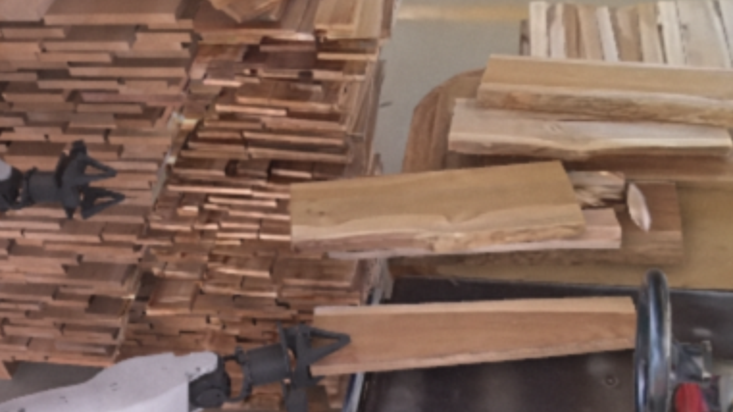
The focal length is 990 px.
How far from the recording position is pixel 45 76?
1.842 m

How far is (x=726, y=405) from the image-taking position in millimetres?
1260

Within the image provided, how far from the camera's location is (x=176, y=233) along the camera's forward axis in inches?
84.84

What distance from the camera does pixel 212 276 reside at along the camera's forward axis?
2.270m

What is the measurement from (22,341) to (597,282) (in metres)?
1.591

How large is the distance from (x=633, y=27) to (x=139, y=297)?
59.79 inches

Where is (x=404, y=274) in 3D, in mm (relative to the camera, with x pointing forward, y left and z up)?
(1651, -63, -113)

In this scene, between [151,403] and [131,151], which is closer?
[151,403]

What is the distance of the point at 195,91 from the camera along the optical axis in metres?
1.938

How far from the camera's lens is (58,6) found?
1710 mm

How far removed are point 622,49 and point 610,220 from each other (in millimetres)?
1198

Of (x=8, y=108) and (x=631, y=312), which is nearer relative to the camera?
(x=631, y=312)

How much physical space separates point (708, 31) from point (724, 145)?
3.662 ft

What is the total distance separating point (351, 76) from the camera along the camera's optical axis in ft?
5.638

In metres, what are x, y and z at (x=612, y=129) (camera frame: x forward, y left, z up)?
(1.780, -0.434, 0.134)

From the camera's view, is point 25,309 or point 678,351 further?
point 25,309

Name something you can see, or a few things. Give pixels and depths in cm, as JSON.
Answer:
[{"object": "black handwheel", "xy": [662, 359], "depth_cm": 111.8}, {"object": "brown plank", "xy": [501, 339], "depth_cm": 146.5}, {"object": "tan plank", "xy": [726, 106], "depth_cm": 178.4}]

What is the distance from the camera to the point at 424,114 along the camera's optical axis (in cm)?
195.9
